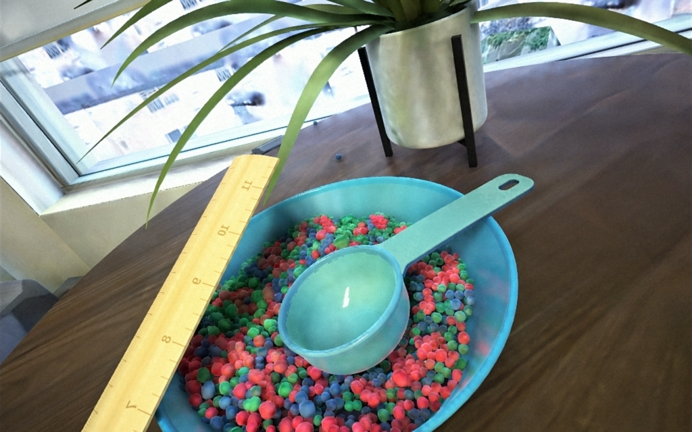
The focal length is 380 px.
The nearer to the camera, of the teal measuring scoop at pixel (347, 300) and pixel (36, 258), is the teal measuring scoop at pixel (347, 300).
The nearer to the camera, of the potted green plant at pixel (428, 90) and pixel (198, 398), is pixel (198, 398).
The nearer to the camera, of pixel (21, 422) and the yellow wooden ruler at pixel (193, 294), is the yellow wooden ruler at pixel (193, 294).
